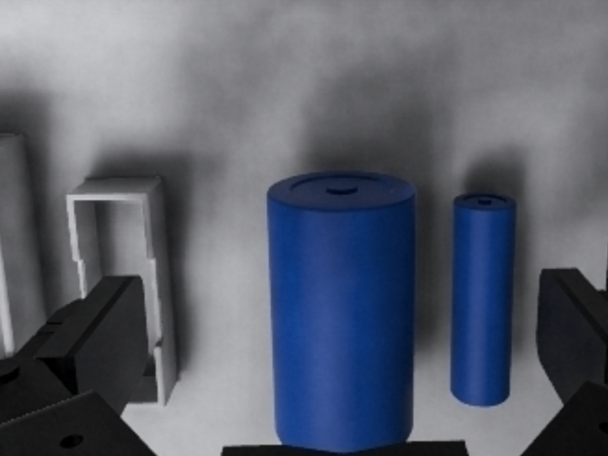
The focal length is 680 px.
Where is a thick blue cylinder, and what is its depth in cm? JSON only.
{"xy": [358, 266], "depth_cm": 13.6}
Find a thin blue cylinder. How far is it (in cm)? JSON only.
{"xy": [486, 366], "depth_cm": 16.1}
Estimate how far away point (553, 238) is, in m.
0.17
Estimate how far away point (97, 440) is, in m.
0.08
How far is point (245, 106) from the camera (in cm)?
16.1
